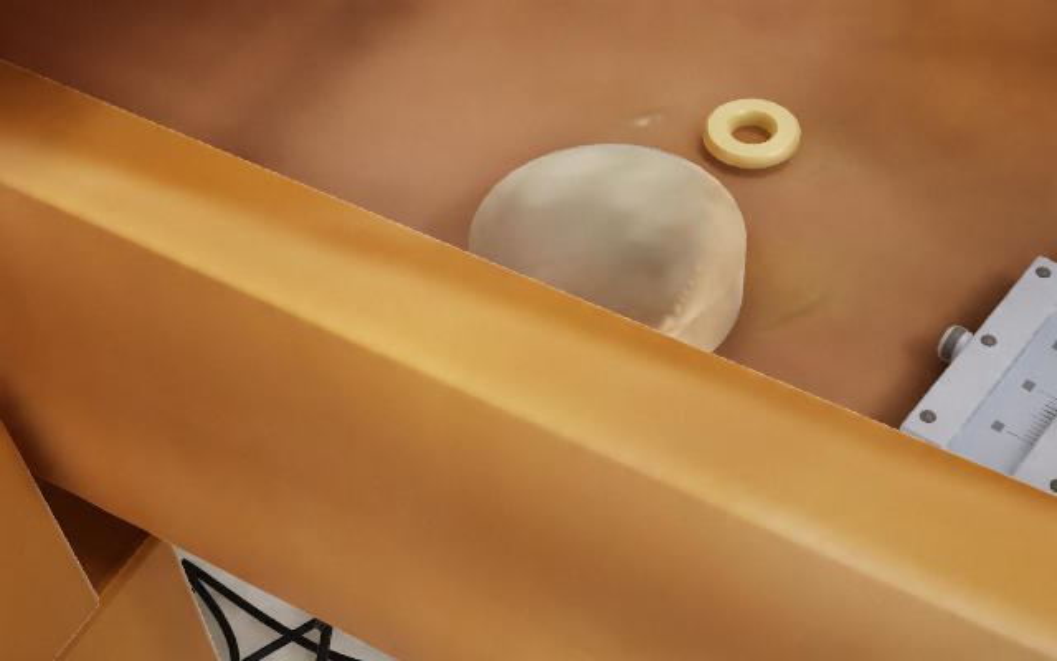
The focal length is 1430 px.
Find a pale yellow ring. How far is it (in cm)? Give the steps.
Pixel: (762, 156)
Edge pixels: (703, 133), (801, 133)
Span in pixels = 801 − 703 = 98 px
Actual span ≈ 1.8 cm
Depth = focal length × actual span ÷ span in pixels = 1430 × 1.8 ÷ 98 = 26.3 cm
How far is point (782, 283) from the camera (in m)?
0.245
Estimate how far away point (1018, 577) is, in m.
0.145
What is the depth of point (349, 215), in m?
0.177
